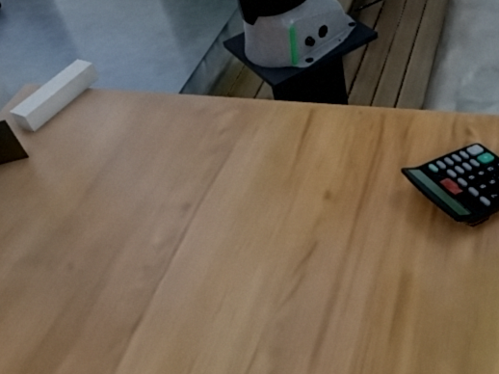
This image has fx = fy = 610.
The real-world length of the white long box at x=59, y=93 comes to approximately 6.8 inches.
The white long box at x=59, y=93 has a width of 2.1 inches.
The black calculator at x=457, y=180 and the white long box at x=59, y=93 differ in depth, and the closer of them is the black calculator.
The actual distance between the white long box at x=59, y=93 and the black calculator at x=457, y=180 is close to 28.4 inches.
